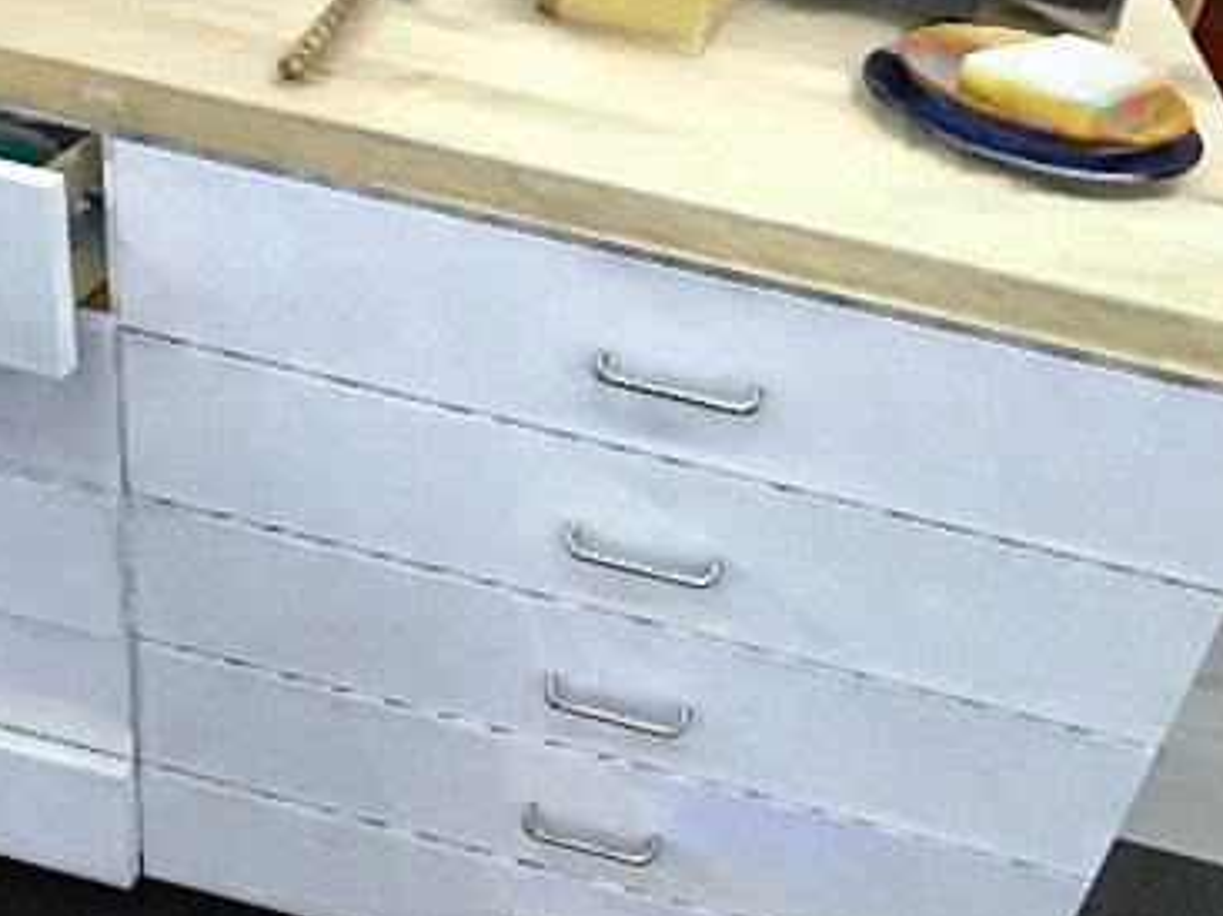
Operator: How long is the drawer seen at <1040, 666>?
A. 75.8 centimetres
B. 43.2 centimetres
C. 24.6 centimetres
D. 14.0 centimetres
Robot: A. 75.8 centimetres
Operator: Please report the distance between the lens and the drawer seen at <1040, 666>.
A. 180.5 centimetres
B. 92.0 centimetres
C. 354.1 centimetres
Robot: B. 92.0 centimetres
